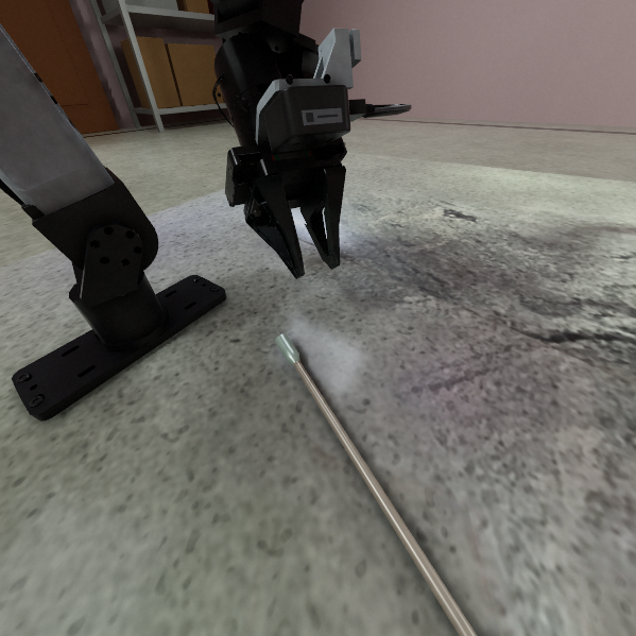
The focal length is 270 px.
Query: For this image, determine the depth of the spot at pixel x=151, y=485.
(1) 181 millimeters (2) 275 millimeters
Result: 1
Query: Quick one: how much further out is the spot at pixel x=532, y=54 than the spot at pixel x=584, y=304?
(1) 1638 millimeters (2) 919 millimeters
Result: 2
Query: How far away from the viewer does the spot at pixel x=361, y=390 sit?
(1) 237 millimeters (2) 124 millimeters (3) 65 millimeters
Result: 1
